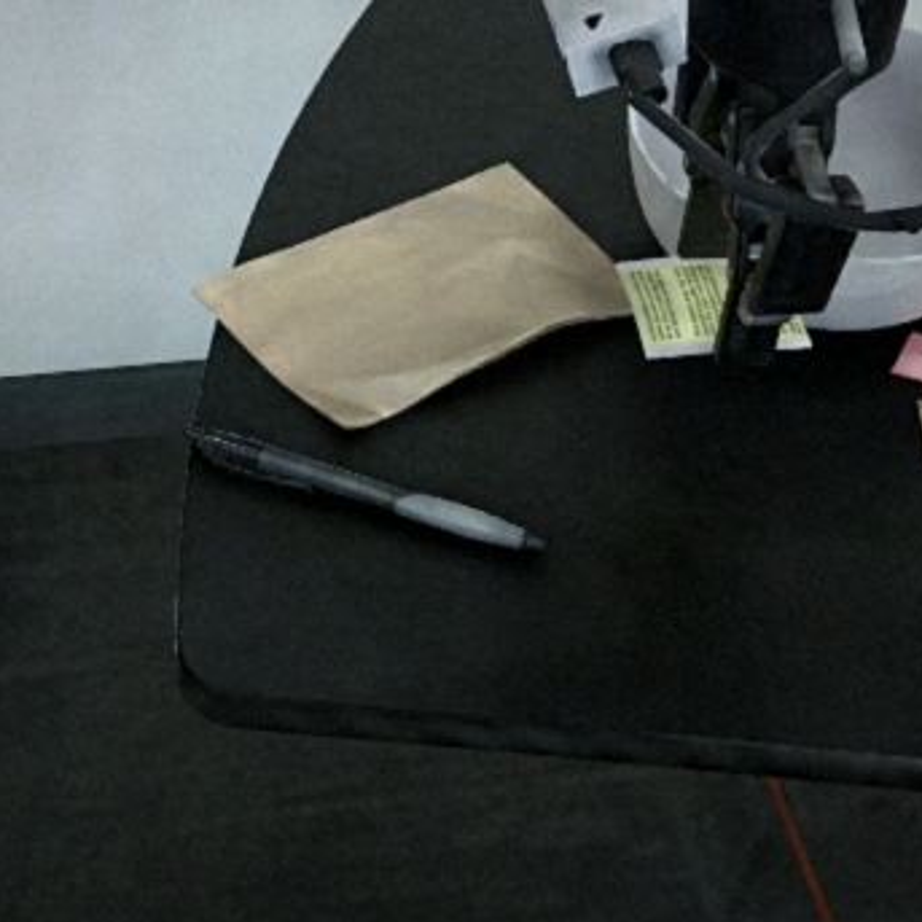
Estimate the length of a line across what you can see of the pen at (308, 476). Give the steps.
True span ≈ 14.5 cm
Edges: (182, 437), (542, 550)
Span in the image = sqrt((542 - 182)^2 + (550 - 437)^2) = 377 px
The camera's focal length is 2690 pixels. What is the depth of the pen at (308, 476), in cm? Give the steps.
Distance from the camera = focal length * true span / span in the image = 2690 * 14.5 / 377 = 103.5 cm
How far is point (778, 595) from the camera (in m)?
1.000
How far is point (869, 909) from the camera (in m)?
2.105
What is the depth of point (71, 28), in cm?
208.8
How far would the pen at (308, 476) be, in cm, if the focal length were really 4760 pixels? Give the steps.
Distance from the camera = focal length * true span / span in the image = 4760 * 14.5 / 377 = 183.1 cm
